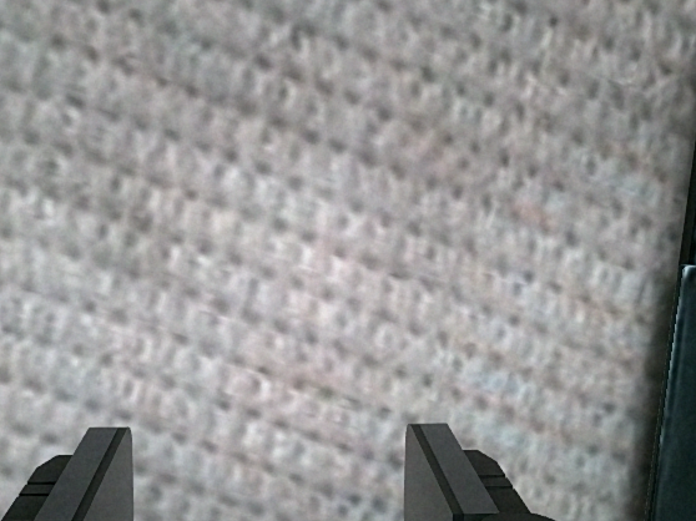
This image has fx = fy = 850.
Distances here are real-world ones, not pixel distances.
Report the point-to-point distance between the point at <656, 484> and the point at <129, 441>.

About 129 mm.

How far away from the viewer does the point at <433, 479> sit?

About 132 mm.

Which one is farther, camera-wise: the point at <129, 441> or the point at <682, 426>?

The point at <682, 426>.

Distance from the point at <682, 426> to the point at <682, 303>?

About 30 mm.

From this vantage point, how far off is the point at <682, 303>?

About 201 mm.

So is the point at <695, 405> further from the camera than 100 mm, would you say?

Yes.

